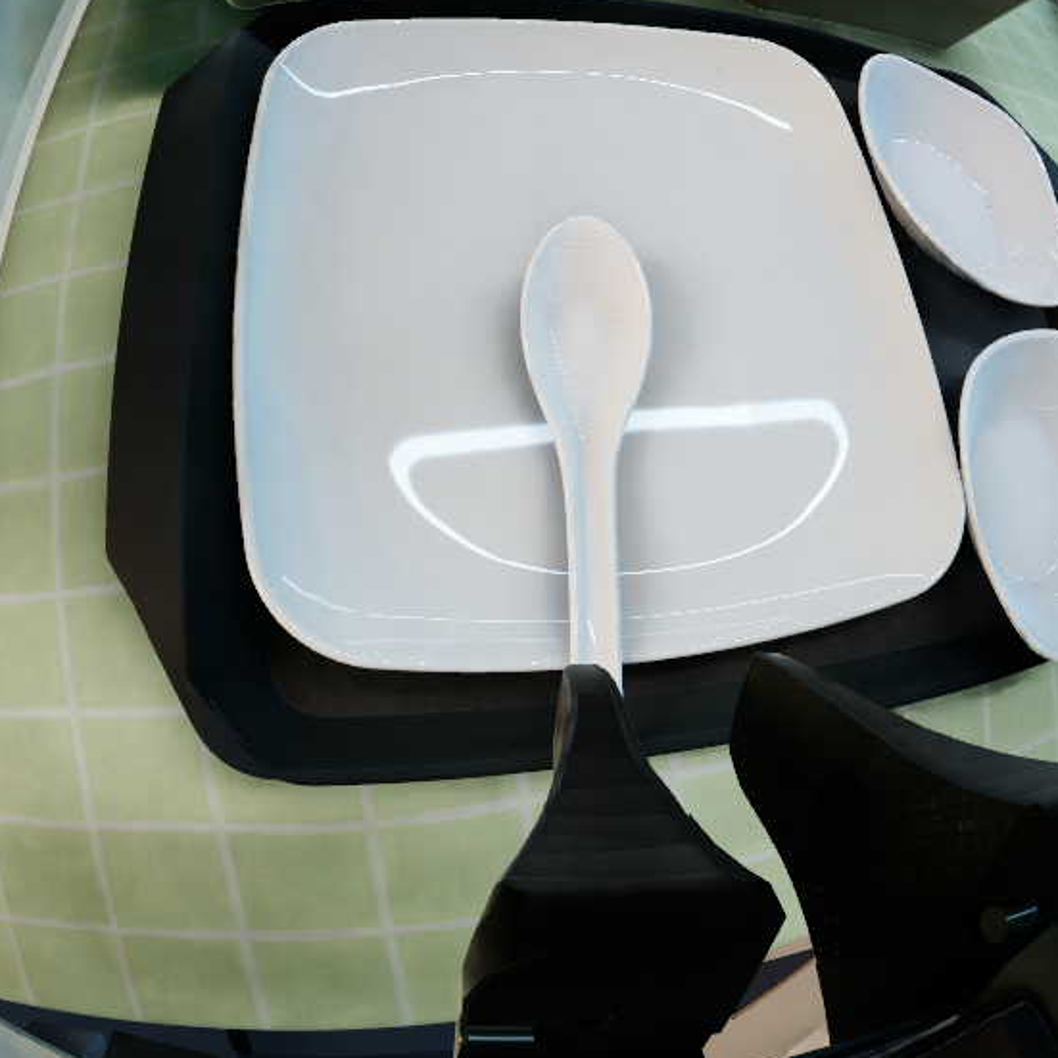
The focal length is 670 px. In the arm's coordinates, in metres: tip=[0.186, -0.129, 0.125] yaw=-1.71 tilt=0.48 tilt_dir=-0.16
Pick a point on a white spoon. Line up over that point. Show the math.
White spoon: at (580, 325)
Where the gripper would land: (594, 677)
Offset right in the image ~ 0.000 m
Offset up in the image ~ 0.104 m
Image right, in the arm's axes = (cos(yaw), sin(yaw)) = (cos(-1.71), sin(-1.71)) = (-0.139, -0.990)
Image up, in the arm's axes = (-sin(yaw), cos(yaw)) = (0.990, -0.139)
Move = offset right * image right + offset up * image up = 0.000 * (-0.139, -0.990) + 0.104 * (0.990, -0.139) = (0.103, -0.014) m
Goal = tip + move = (0.186, -0.129) + (0.103, -0.014) = (0.289, -0.143) m
Distance to move = sqrt(0.103**2 + (-0.014)**2) = 0.104 m
Lined up already (within 0.02 m)? 0.104 >= 0.02, so no
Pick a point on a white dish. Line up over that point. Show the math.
White dish: at (995, 214)
Where the gripper would land: (594, 677)
Offset right in the image ~ 0.227 m
Offset up in the image ~ 0.199 m
Image right, in the arm's axes = (cos(yaw), sin(yaw)) = (cos(-1.71), sin(-1.71)) = (-0.139, -0.990)
Image up, in the arm's axes = (-sin(yaw), cos(yaw)) = (0.990, -0.139)
Move = offset right * image right + offset up * image up = 0.227 * (-0.139, -0.990) + 0.199 * (0.990, -0.139) = (0.165, -0.252) m
Goal = tip + move = (0.186, -0.129) + (0.165, -0.252) = (0.351, -0.381) m
Distance to move = sqrt(0.165**2 + (-0.252)**2) = 0.301 m
Lined up already (within 0.02 m)? 0.301 >= 0.02, so no
